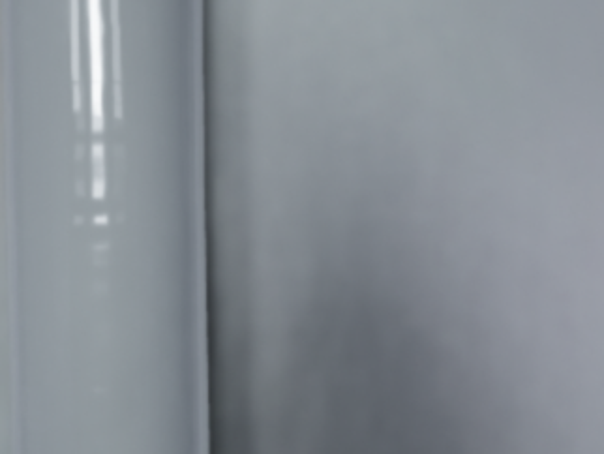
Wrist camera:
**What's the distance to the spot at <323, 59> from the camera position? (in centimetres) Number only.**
36.3

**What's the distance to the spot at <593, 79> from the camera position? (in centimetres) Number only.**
36.3

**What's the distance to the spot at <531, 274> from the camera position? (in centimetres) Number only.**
36.8

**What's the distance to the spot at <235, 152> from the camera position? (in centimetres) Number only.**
36.5

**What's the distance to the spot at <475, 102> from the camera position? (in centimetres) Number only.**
36.3

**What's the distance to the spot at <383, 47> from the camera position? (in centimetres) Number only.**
36.2

